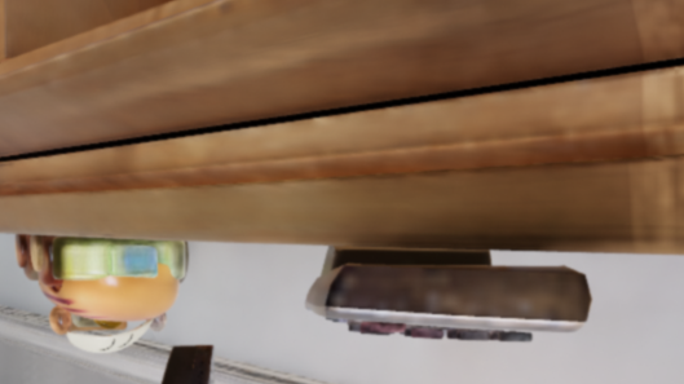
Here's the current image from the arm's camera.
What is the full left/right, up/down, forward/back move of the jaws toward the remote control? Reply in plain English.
The arm brings its fingertips to the remote control by translating the gripper 0.006 meters left, 0.011 meters up and 0.015 meters forward.

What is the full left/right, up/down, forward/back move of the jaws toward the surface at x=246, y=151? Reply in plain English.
The arm brings its fingertips to the surface at x=246, y=151 by translating the gripper 0.039 meters left, 0.007 meters up and 0.142 meters forward.

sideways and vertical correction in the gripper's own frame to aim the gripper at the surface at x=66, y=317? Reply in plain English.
The sideways and vertical offset from the gripper's axis to the surface at x=66, y=317 is 0.152 meters left and 0.143 meters down.

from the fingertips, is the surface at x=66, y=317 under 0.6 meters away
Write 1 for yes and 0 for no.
1

